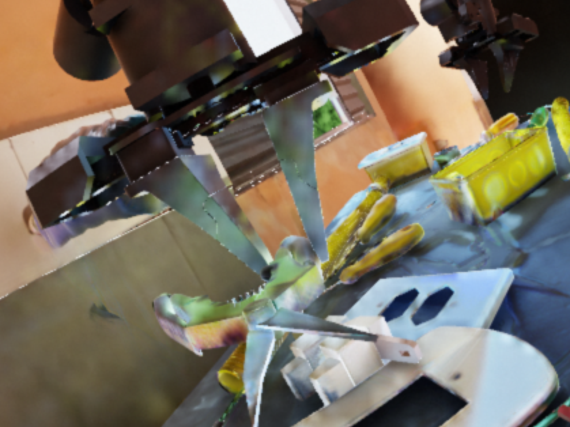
The yellow junction box @ 489,169 is at a depth of 0.302 m.
The range from the camera to the green snips @ 295,278 is 0.138 m.
The photo places the point at 86,210 at a depth of 0.193 m.
From where the picture was taken, the point at 309,82 is about 0.158 m away.
